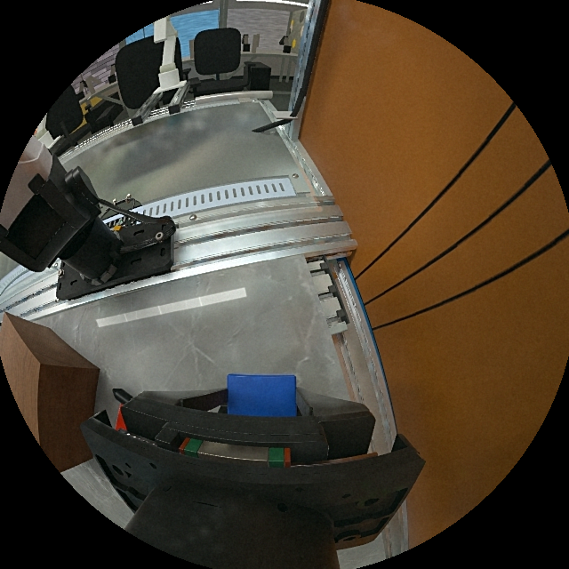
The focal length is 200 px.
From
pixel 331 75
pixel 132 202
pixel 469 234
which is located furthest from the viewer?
pixel 132 202

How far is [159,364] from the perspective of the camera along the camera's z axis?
0.163 meters

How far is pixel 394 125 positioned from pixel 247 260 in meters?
0.206

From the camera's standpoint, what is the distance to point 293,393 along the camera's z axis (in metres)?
0.112

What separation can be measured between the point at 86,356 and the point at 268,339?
225mm

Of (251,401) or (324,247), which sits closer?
(251,401)

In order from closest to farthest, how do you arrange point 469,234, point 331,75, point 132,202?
point 469,234
point 331,75
point 132,202

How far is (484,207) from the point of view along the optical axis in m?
0.078

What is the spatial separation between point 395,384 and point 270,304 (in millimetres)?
186

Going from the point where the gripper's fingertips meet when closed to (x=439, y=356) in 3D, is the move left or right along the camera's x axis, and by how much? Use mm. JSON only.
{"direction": "right", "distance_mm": 156}

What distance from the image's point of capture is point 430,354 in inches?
5.89

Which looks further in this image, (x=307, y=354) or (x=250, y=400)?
(x=307, y=354)

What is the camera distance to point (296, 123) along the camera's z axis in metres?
0.292

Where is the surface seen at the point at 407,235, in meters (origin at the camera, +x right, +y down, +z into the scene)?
(0.114, -0.046, 0.160)

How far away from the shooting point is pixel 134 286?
0.188m

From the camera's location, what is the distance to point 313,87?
0.210m

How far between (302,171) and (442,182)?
0.742ft

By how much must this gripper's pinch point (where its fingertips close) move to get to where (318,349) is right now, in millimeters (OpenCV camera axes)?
(48, -14, 63)

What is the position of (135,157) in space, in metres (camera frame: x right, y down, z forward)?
(-0.288, -0.245, 0.260)

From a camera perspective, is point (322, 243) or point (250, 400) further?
point (322, 243)

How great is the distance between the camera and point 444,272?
12.7 centimetres

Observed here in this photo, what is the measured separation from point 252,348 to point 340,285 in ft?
0.491

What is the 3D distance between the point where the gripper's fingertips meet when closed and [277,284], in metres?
0.114

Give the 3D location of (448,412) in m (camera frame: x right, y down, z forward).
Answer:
(0.157, 0.123, 0.120)

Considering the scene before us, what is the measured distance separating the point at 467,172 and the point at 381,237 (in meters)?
0.119

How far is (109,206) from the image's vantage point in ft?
0.426

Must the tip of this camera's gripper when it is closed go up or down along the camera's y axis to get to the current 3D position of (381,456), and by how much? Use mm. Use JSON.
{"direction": "up", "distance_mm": 36}
